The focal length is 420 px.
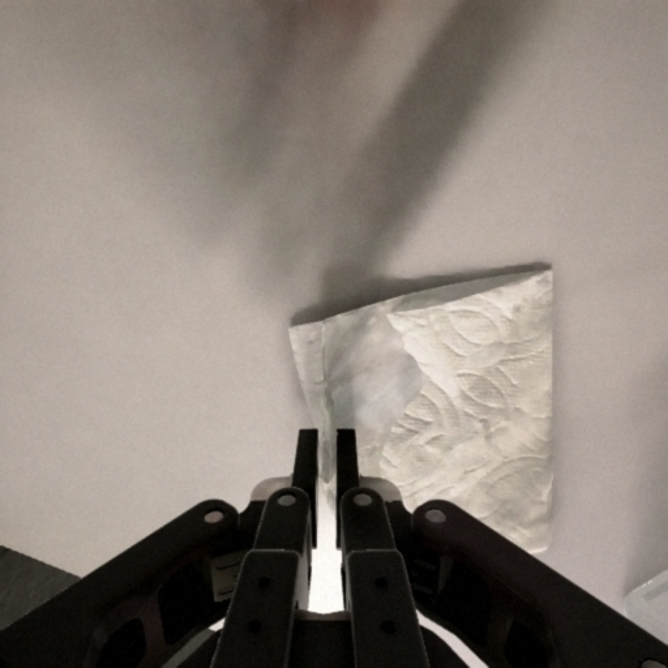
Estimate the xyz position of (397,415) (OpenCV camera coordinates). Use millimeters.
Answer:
(25, 32, 163)

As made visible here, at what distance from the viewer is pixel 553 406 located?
168mm

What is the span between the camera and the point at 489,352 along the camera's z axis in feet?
0.504

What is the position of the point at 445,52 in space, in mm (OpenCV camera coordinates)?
(31, -78, 116)

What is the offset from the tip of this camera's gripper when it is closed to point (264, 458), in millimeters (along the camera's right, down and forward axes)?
(-27, 8, 21)

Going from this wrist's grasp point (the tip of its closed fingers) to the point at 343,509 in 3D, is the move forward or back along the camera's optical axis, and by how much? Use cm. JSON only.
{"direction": "back", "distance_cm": 5.0}

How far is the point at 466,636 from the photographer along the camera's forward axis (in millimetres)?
100

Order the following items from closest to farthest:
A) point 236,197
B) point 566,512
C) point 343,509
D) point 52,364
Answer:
point 343,509 → point 236,197 → point 52,364 → point 566,512

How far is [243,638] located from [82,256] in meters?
0.125

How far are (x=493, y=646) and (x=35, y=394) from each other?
0.573 feet

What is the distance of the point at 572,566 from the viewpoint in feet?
0.692

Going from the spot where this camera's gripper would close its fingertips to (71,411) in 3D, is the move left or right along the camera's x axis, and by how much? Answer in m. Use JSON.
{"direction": "left", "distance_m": 0.103}

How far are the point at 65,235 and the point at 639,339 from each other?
0.205 m

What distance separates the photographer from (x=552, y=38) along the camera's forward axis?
115 mm

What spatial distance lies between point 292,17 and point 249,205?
0.051 metres

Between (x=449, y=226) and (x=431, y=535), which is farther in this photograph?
(x=449, y=226)

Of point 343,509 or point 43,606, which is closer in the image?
point 43,606

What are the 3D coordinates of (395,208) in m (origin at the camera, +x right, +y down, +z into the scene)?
(0.020, -0.040, 0.134)

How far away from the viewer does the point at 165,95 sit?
0.120 metres

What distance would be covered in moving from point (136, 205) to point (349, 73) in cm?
7.6

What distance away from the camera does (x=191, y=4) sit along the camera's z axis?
111 mm

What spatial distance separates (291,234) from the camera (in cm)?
13.8

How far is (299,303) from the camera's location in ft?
0.487

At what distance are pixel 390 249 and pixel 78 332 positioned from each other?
0.116m

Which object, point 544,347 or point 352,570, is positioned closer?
point 352,570

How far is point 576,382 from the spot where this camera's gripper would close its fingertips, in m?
0.100

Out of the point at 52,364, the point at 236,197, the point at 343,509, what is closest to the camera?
the point at 343,509
